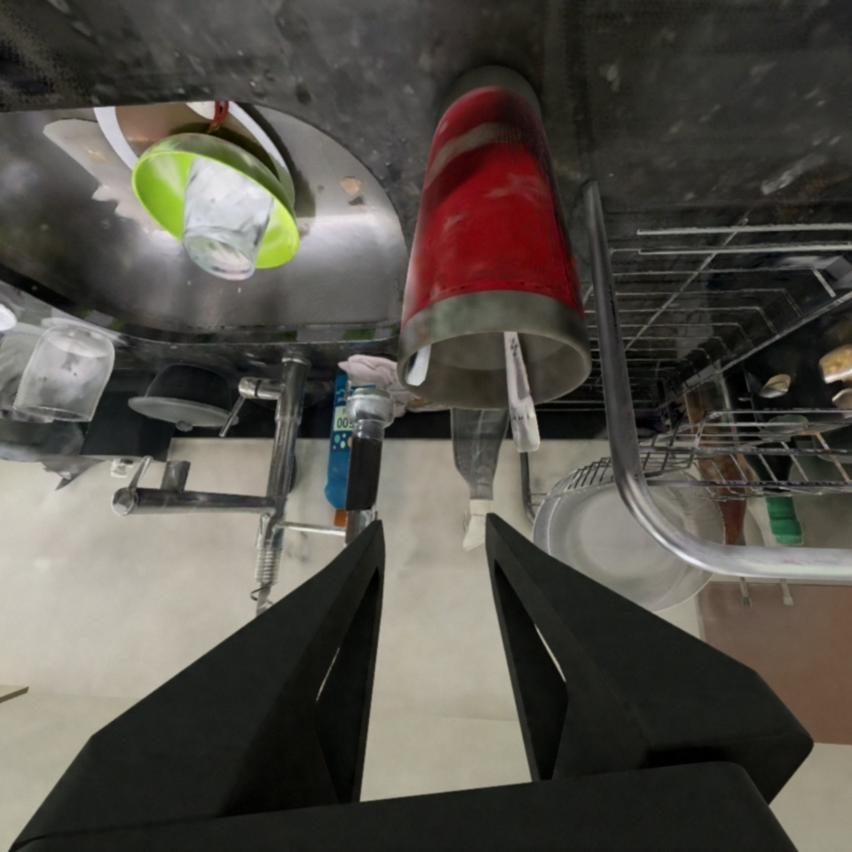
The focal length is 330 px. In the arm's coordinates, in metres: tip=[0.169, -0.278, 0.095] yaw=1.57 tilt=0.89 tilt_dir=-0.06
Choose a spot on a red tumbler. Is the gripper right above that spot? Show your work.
Red tumbler: at (461, 287)
Going straight down, the gripper lands at: (442, 296)
Error right in the picture ≈ 0.007 m
Error up in the picture ≈ 0.008 m
Picture right, in the arm's axes = (cos(yaw), sin(yaw)) = (cos(1.57), sin(1.57)) = (0.001, 1.000)
Picture up, in the arm's axes = (-sin(yaw), cos(yaw)) = (-1.000, 0.001)
Move = error right × picture right + error up × picture up = 0.007 × (0.001, 1.000) + 0.008 × (-1.000, 0.001) = (-0.008, 0.007) m
New position = tip + move = (0.169, -0.278) + (-0.008, 0.007) = (0.161, -0.271) m
Distance to move = √((-0.008)² + 0.007²) = 0.011 m
Lined up (within 0.02 m)? 0.011 < 0.02, so yes
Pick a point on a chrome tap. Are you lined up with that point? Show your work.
Chrome tap: at (364, 408)
Going straight down, the gripper lands at: (442, 296)
Error right in the picture ≈ -0.072 m
Error up in the picture ≈ -0.193 m
Picture right, in the arm's axes = (cos(yaw), sin(yaw)) = (cos(1.57), sin(1.57)) = (0.001, 1.000)
Picture up, in the arm's axes = (-sin(yaw), cos(yaw)) = (-1.000, 0.001)
Move = error right × picture right + error up × picture up = -0.072 × (0.001, 1.000) + (-0.193) × (-1.000, 0.001) = (0.193, -0.072) m
New position = tip + move = (0.169, -0.278) + (0.193, -0.072) = (0.362, -0.350) m
Distance to move = √(0.193² + (-0.072)²) = 0.206 m
Lined up (within 0.02 m)? 0.206 ≥ 0.02, so no
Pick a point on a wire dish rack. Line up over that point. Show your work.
Wire dish rack: at (815, 565)
Going straight down, the gripper lands at: (442, 296)
Error right in the picture ≈ 0.191 m
Error up in the picture ≈ -0.052 m
Picture right, in the arm's axes = (cos(yaw), sin(yaw)) = (cos(1.57), sin(1.57)) = (0.001, 1.000)
Picture up, in the arm's axes = (-sin(yaw), cos(yaw)) = (-1.000, 0.001)
Move = error right × picture right + error up × picture up = 0.191 × (0.001, 1.000) + (-0.052) × (-1.000, 0.001) = (0.052, 0.191) m
New position = tip + move = (0.169, -0.278) + (0.052, 0.191) = (0.221, -0.087) m
Distance to move = √(0.052² + 0.191²) = 0.198 m
Lined up to begin with (within 0.02 m)? 0.198 ≥ 0.02, so no
